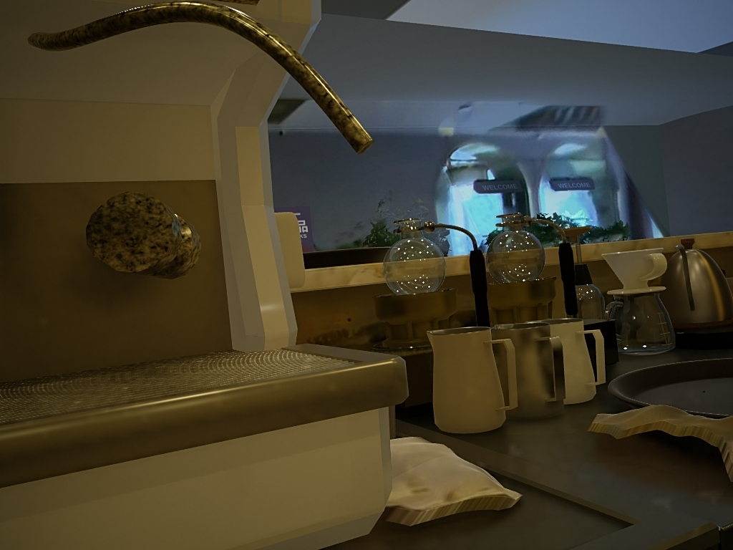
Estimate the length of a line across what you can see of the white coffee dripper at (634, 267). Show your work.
Real size ≈ 7.7 cm
Edges: (633, 250), (637, 293)
Apparent size = √((637 − 633)² + (293 − 250)²) = 43 px
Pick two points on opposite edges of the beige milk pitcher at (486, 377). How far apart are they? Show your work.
Real size ≈ 9.8 cm
Edges: (433, 383), (516, 375)
Apparent size = √((516 − 433)² + (383 − 375)²) = 83 px
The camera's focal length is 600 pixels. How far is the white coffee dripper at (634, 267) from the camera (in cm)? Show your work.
Distance = focal length × real size / apparent size = 600 × 7.7 / 43 = 107.4 cm
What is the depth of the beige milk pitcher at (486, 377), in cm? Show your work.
Distance = focal length × real size / apparent size = 600 × 9.8 / 83 = 70.8 cm
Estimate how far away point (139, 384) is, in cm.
36.7
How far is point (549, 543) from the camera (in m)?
0.402
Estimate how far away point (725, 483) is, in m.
0.473
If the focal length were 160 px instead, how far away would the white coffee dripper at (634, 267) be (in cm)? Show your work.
Distance = focal length × real size / apparent size = 160 × 7.7 / 43 = 28.7 cm
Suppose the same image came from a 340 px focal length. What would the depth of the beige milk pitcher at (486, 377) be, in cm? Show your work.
Distance = focal length × real size / apparent size = 340 × 9.8 / 83 = 40.1 cm
